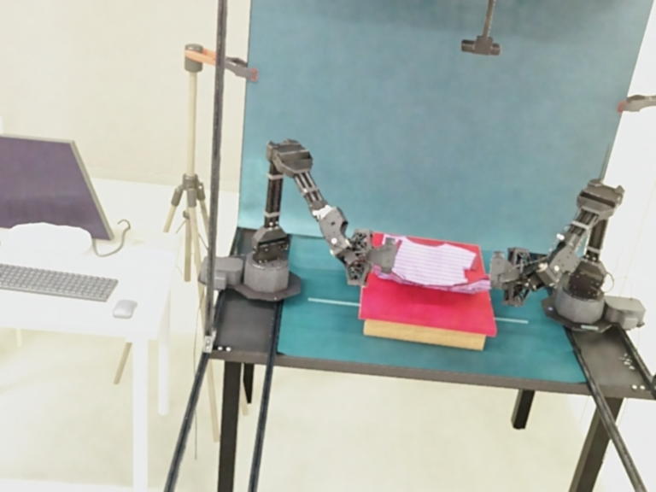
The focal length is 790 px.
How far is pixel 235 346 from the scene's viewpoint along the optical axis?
2.079 m

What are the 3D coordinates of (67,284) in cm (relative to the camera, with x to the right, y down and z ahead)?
(-74.6, 11.1, 227.1)

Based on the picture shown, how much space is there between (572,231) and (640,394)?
0.480 meters

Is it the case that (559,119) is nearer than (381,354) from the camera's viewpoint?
No

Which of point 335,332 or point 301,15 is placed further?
point 301,15

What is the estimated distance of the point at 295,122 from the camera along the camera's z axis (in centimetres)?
253.0

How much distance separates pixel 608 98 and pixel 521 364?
0.925 metres

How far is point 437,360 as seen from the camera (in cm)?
211.6

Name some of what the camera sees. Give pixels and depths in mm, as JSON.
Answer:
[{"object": "computer mouse", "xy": [129, 308], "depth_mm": 2166}, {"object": "board", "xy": [396, 308], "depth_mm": 2174}, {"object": "computer keyboard", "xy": [51, 284], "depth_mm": 2256}]

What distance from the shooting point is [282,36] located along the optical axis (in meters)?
2.407

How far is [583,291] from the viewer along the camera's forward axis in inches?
90.86

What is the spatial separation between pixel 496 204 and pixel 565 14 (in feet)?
2.103

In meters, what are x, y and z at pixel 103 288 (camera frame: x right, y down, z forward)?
(-0.642, 0.121, 2.265)

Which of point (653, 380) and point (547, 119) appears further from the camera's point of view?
point (547, 119)

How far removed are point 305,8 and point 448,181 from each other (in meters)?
0.725

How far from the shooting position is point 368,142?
8.394 feet

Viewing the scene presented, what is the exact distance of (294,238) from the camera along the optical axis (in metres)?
2.655

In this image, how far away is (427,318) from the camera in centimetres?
214.7
